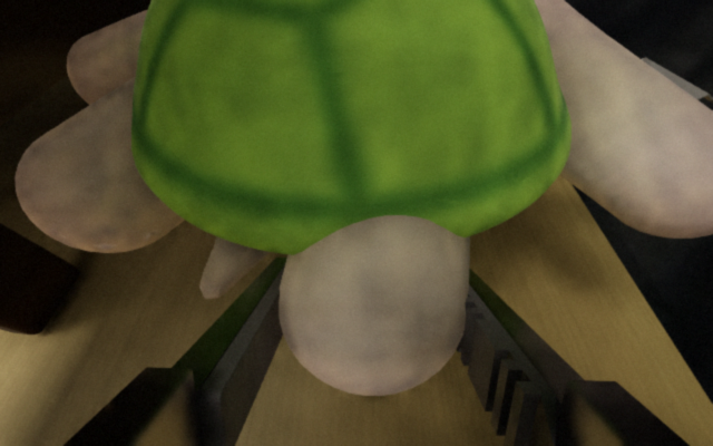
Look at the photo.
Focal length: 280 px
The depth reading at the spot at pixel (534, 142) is 6.6 centimetres.
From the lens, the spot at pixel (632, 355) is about 13.6 centimetres away.
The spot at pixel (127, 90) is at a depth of 8.2 centimetres.
